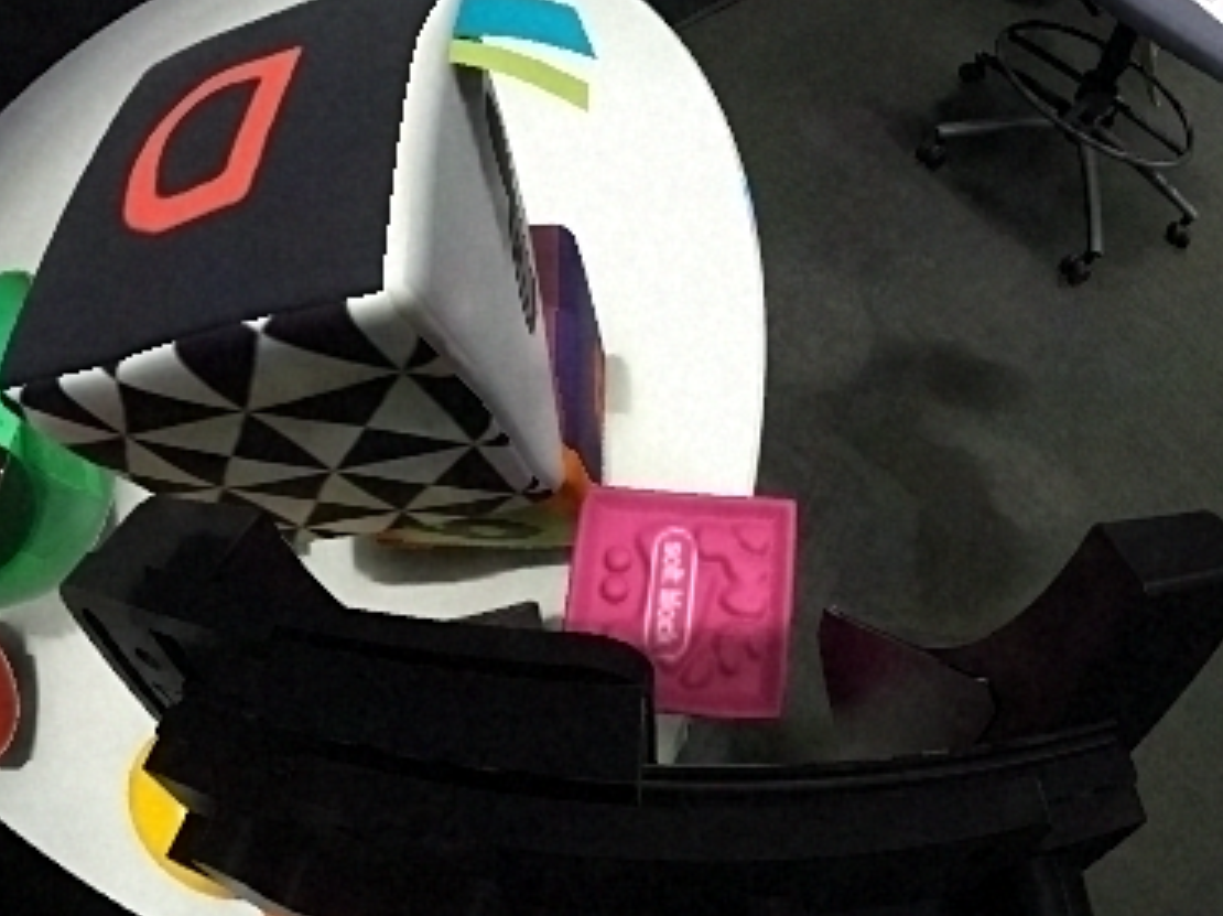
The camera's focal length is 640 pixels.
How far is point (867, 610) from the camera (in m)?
0.862
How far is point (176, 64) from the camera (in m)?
0.091
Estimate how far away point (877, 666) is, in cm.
10.7
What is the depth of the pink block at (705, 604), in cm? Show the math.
Physical size: about 5.3 cm
Endpoints: (568, 594), (791, 611)
Size in pixels = sqrt((791 - 568)^2 + (611 - 594)^2) = 224 px
Distance from the camera = focal length * physical size / size in pixels = 640 * 5.3 / 224 = 15.1 cm
